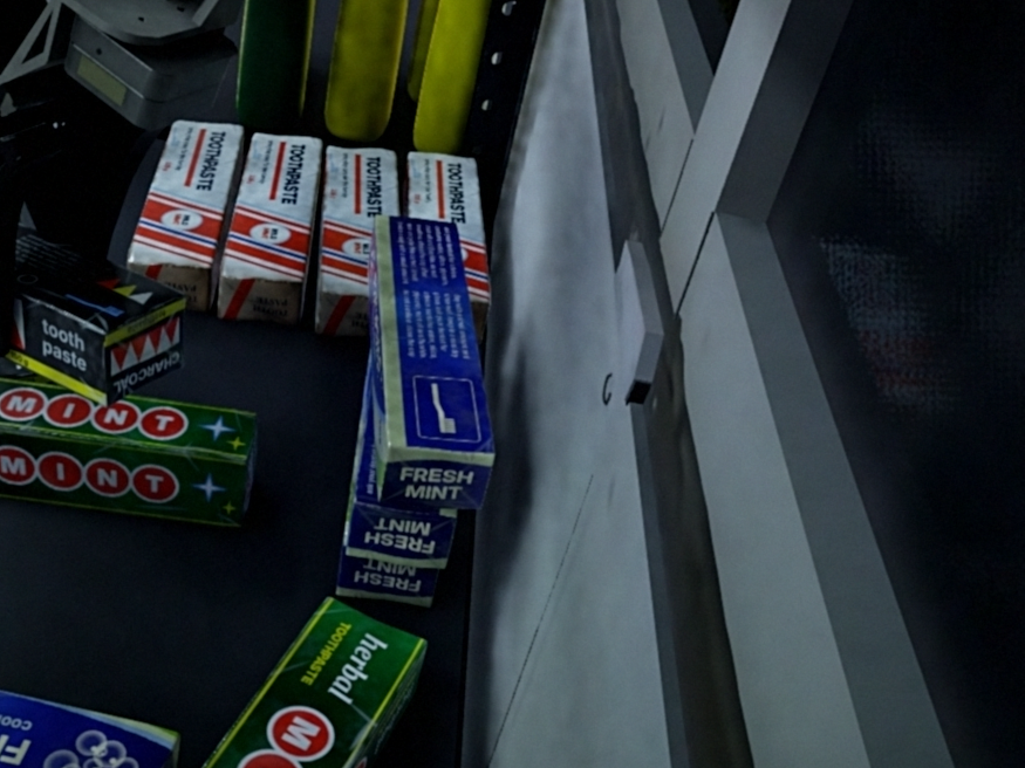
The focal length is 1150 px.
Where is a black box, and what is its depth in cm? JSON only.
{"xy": [57, 319], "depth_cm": 45.9}
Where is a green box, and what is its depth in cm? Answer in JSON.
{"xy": [47, 423], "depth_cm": 55.8}
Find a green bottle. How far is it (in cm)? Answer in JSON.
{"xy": [285, 1], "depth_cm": 87.7}
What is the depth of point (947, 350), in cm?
20.6
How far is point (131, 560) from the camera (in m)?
0.562
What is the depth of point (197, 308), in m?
0.727
